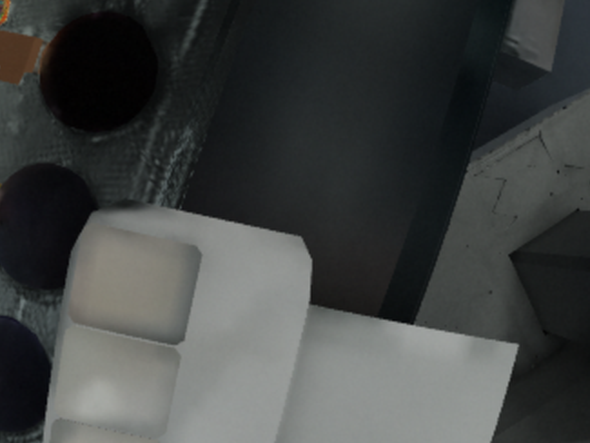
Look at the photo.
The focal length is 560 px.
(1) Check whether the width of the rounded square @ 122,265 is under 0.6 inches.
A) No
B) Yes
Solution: A
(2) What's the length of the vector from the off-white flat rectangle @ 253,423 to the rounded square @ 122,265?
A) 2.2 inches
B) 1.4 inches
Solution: A
